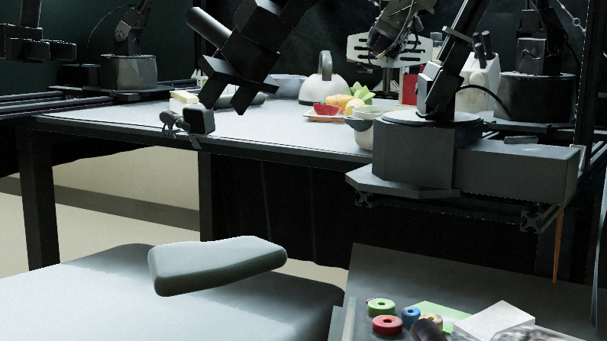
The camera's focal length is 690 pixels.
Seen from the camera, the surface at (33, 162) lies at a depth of 1510 millimeters.
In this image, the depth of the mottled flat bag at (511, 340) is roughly 721 millimeters.
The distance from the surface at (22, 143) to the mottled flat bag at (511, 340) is 1172 millimeters.
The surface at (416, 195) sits 669 millimeters from the camera.
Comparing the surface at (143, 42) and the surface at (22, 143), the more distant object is the surface at (143, 42).
